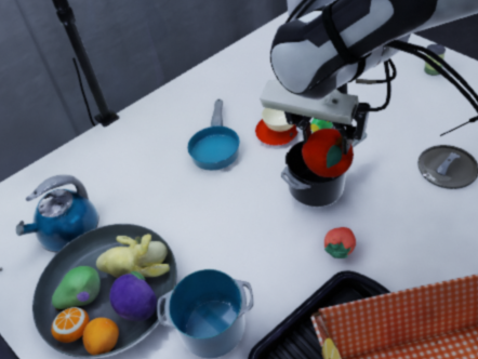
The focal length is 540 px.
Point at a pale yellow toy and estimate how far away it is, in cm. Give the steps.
Location: (151, 252)
Opposite edges: (99, 257), (166, 255)
Size in pixels = sqrt((166 - 99)**2 + (257 - 255)**2) = 67 px
Physical size ~ 11.6 cm
Distance from the camera = focal length * physical size / size in pixels = 540 * 11.6 / 67 = 93.5 cm
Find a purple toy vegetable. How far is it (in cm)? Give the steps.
Location: (131, 297)
Opposite edges: (118, 277), (145, 318)
Size in pixels = sqrt((145 - 118)**2 + (318 - 277)**2) = 49 px
Physical size ~ 8.1 cm
Distance from the camera = focal length * physical size / size in pixels = 540 * 8.1 / 49 = 89.3 cm
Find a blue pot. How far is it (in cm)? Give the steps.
Location: (213, 322)
Opposite edges: (180, 280), (240, 338)
Size in pixels = sqrt((240 - 180)**2 + (338 - 280)**2) = 83 px
Physical size ~ 12.9 cm
Distance from the camera = focal length * physical size / size in pixels = 540 * 12.9 / 83 = 83.9 cm
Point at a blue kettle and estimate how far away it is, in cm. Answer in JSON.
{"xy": [51, 227], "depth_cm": 100.0}
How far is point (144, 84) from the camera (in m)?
2.010
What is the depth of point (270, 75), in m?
1.350
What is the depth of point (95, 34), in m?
1.761
